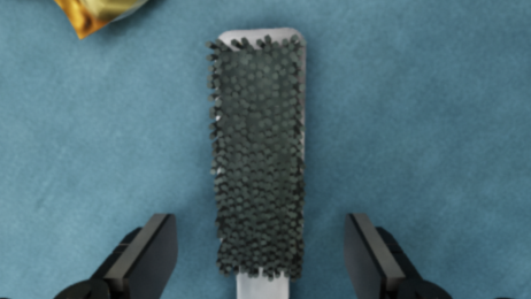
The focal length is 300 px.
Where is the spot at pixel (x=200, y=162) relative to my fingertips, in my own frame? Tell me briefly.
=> Roughly 2.8 cm left, 2.2 cm up and 2.2 cm forward.
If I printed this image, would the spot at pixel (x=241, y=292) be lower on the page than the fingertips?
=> Yes.
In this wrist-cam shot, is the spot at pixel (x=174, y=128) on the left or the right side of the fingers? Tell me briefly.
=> The spot at pixel (x=174, y=128)? left.
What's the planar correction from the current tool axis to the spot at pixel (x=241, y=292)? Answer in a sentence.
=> The move is 0.9 cm left and 3.7 cm down.
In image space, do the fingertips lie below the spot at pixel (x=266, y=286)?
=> No.
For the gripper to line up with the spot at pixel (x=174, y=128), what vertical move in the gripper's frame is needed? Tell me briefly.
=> Just 3.8 cm up.
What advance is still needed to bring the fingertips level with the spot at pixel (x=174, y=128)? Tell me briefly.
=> Something like 2.2 cm.
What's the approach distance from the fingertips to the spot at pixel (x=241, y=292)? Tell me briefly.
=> About 1.2 cm.
